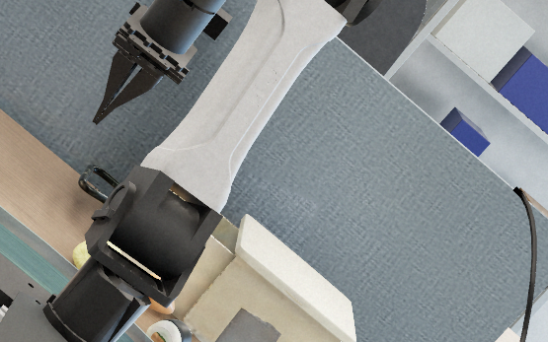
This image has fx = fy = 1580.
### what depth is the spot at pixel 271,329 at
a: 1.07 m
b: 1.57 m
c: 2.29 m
b

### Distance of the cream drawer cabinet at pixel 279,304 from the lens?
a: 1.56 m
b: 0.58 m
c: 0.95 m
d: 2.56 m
a

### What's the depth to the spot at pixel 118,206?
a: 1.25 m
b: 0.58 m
a

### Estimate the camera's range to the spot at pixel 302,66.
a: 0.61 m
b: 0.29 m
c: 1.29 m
c

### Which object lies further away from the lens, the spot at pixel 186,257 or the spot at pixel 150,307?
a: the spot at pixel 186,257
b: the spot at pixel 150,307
b

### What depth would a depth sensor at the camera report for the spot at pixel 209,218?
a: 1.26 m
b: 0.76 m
a

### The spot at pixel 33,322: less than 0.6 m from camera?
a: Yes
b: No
b

